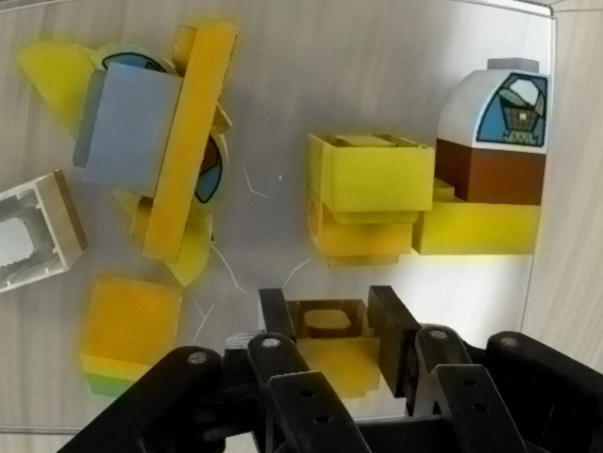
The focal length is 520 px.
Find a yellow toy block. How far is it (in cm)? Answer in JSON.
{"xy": [391, 176], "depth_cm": 14.5}
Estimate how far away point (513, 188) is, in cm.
16.5
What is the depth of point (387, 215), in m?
0.15
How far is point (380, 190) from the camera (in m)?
0.15
